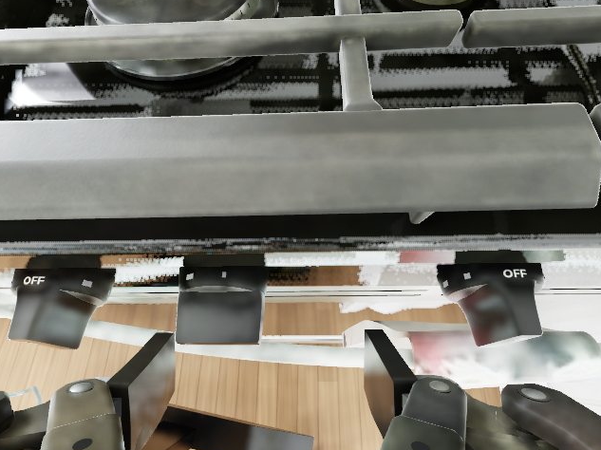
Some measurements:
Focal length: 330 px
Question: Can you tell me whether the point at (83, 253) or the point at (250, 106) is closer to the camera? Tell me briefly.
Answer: Going with the point at (83, 253).

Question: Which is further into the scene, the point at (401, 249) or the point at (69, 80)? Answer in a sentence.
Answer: The point at (69, 80) is further.

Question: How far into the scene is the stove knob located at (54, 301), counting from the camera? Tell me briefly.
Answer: 176 millimetres from the camera.

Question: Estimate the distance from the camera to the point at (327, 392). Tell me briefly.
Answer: Somewhere near 959 millimetres.

